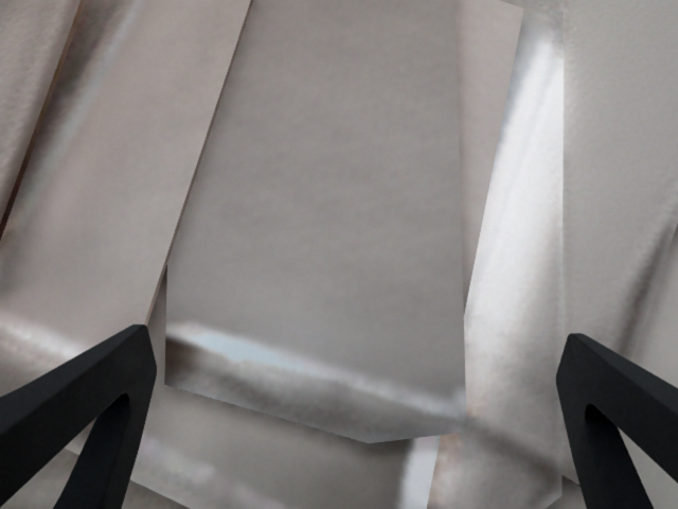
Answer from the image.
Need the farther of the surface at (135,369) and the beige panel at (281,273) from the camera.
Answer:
The beige panel at (281,273).
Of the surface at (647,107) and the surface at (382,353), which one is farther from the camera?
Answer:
The surface at (647,107).
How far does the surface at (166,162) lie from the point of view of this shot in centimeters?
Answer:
16.6 centimetres.
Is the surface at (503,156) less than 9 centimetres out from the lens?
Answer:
No.
